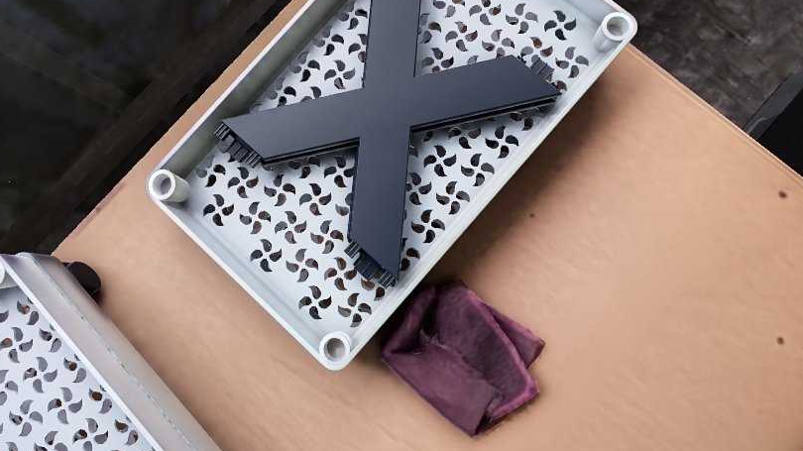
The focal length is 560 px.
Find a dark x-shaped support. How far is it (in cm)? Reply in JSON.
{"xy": [474, 119], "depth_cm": 35.9}
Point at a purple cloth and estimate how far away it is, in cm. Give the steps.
Position in the image: (458, 330)
Edge pixels: (404, 312), (524, 402)
Apparent span = √((524 - 404)² + (402 - 312)²) = 150 px
True span ≈ 9.6 cm
Distance = focal length · true span / apparent span = 560 · 9.6 / 150 = 35.8 cm
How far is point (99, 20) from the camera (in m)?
0.545
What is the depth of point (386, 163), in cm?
35.0
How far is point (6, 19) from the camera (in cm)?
48.7
